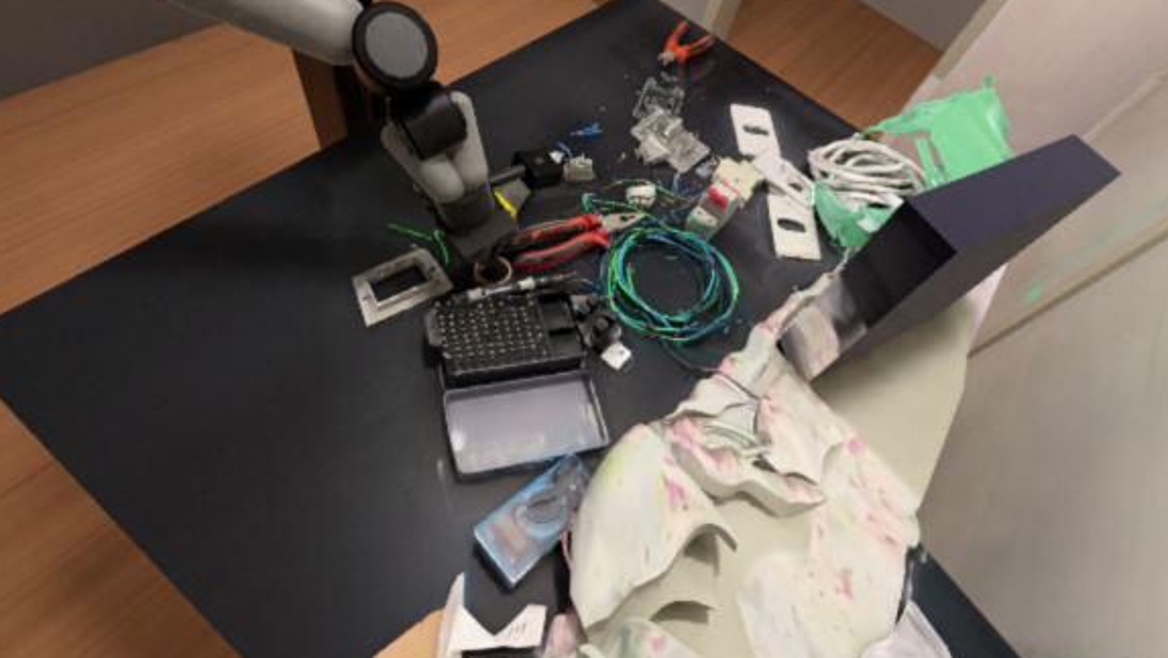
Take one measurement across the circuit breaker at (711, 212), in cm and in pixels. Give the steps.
Physical size ~ 8.3 cm
Opposite edges: (695, 238), (730, 185)
Size in the image = sqrt((730 - 695)**2 + (238 - 185)**2) = 64 px
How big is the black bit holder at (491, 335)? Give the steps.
Physical size ~ 15.0 cm
Opposite edges: (439, 347), (577, 325)
Size in the image = sqrt((577 - 439)**2 + (347 - 325)**2) = 140 px
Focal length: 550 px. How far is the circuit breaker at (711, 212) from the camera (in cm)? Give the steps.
Distance from the camera = focal length * physical size / size in the image = 550 * 8.3 / 64 = 71.3 cm
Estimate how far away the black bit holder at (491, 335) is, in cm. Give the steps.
Distance from the camera = focal length * physical size / size in the image = 550 * 15.0 / 140 = 58.9 cm
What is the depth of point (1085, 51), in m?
1.599
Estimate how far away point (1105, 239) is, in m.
1.145
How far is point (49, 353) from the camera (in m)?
0.532
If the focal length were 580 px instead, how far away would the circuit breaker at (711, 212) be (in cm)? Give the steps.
Distance from the camera = focal length * physical size / size in the image = 580 * 8.3 / 64 = 75.2 cm
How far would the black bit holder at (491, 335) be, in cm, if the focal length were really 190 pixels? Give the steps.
Distance from the camera = focal length * physical size / size in the image = 190 * 15.0 / 140 = 20.4 cm
